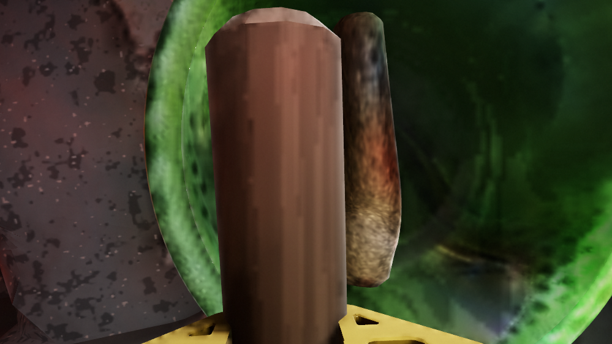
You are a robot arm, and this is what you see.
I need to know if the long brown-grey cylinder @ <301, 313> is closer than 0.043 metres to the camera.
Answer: no
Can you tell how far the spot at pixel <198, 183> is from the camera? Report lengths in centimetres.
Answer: approx. 16.7 centimetres
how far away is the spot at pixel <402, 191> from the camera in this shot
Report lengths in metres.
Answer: approx. 0.272 metres
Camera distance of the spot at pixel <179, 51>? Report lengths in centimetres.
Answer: approx. 14.7 centimetres
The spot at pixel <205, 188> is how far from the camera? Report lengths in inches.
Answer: approx. 6.9 inches
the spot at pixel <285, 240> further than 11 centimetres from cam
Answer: no
